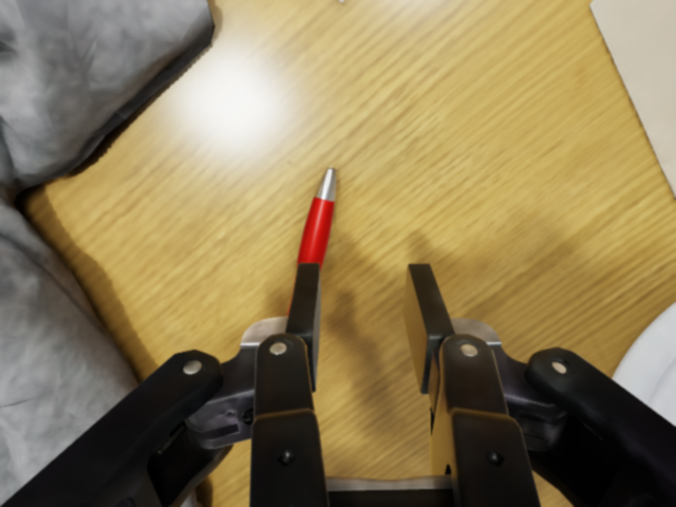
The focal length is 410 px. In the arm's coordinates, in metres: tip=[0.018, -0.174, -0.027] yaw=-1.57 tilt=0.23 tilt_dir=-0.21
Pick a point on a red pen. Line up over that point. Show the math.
Red pen: at (318, 216)
Spot straight below the gripper: (347, 237)
Gap right in the picture ≈ -0.015 m
Gap up in the picture ≈ 0.013 m
Picture right, in the arm's axes = (cos(yaw), sin(yaw)) = (cos(-1.57), sin(-1.57)) = (0.001, -1.000)
Picture up, in the arm's axes = (-sin(yaw), cos(yaw)) = (1.000, 0.001)
Move = gap right · picture right + gap up · picture up = -0.015 · (0.001, -1.000) + 0.013 · (1.000, 0.001) = (0.013, 0.015) m
New position = tip + move = (0.018, -0.174) + (0.013, 0.015) = (0.031, -0.159) m
Length of the move = √(0.013² + 0.015²) = 0.01985 m
Lined up to begin with (within 0.02 m)? 0.01985 < 0.02, so yes
